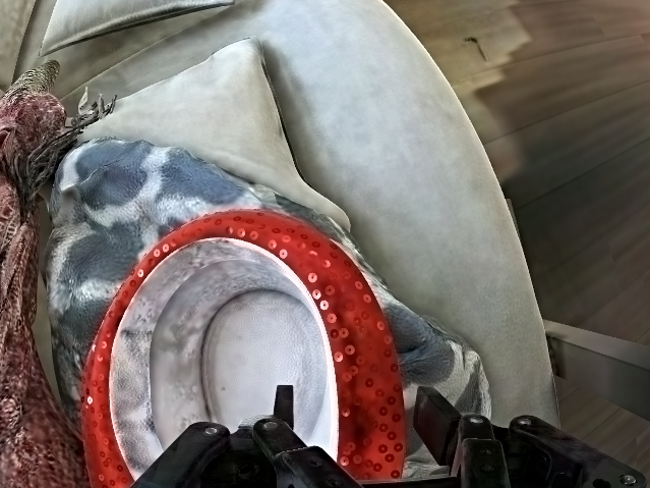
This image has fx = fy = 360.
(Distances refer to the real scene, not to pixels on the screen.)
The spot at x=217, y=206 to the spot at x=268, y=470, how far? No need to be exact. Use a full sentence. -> The actual distance between the spot at x=217, y=206 and the spot at x=268, y=470 is close to 23 cm.
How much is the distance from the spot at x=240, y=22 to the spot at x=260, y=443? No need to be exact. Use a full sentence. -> As the crow flies, the spot at x=240, y=22 to the spot at x=260, y=443 is 55 cm.
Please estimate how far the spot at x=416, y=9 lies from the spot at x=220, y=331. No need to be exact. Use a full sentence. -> A string stretched from the spot at x=416, y=9 to the spot at x=220, y=331 would measure 105 cm.
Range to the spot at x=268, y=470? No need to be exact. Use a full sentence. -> From the lens, the spot at x=268, y=470 is about 10 cm away.
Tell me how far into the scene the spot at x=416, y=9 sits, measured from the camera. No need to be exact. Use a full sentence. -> Measured from the camera, the spot at x=416, y=9 is 90 cm away.
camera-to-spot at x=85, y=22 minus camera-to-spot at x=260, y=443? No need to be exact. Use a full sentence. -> The spot at x=85, y=22 is farther from the camera than the spot at x=260, y=443 by 31 cm.
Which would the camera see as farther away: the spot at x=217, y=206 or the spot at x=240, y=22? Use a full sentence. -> Between the spot at x=217, y=206 and the spot at x=240, y=22, the greater distance from the camera belongs to the spot at x=240, y=22.
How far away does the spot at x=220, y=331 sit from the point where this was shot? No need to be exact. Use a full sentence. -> The distance between the lens and the spot at x=220, y=331 is 27 cm.
